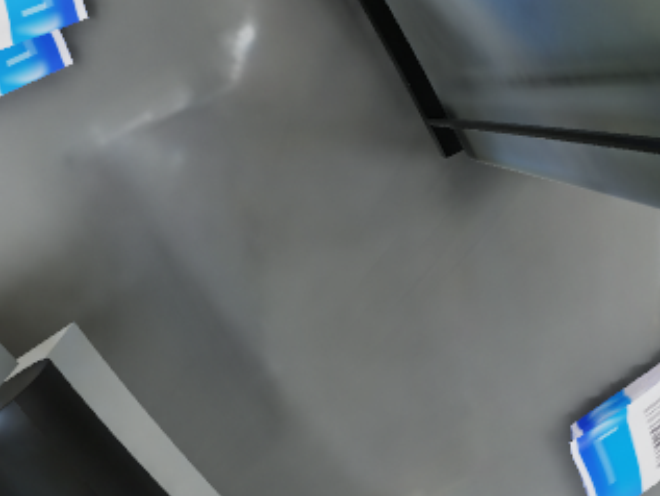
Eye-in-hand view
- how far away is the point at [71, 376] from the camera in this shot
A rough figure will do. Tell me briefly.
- It's roughly 7 inches from the lens.
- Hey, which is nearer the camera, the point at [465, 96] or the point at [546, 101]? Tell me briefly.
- The point at [546, 101] is closer.
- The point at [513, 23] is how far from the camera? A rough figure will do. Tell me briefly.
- It's roughly 4 inches from the lens.
